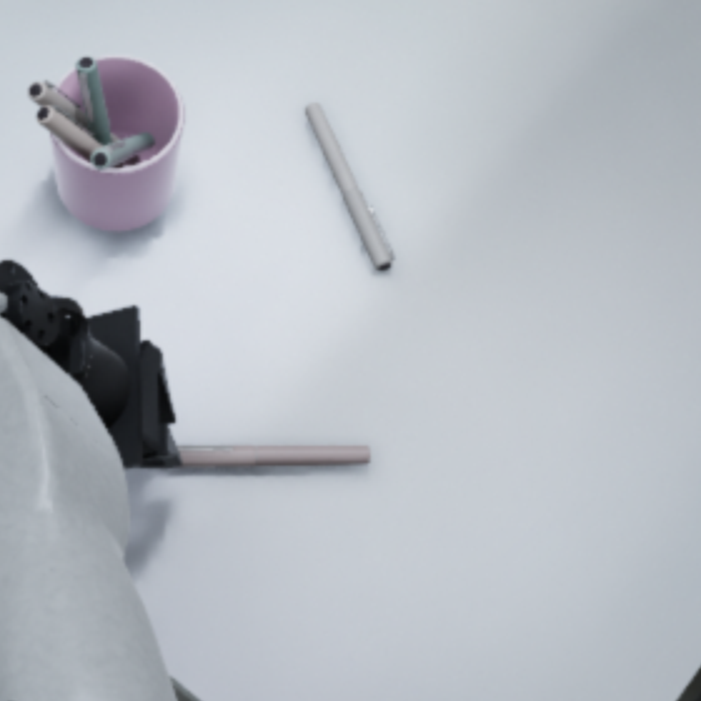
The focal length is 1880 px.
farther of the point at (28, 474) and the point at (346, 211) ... The point at (346, 211)
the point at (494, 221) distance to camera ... 1.35 meters
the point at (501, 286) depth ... 1.33 meters
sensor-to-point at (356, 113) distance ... 1.37 meters
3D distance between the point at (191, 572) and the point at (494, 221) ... 0.34 meters
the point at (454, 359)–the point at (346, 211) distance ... 0.13 meters
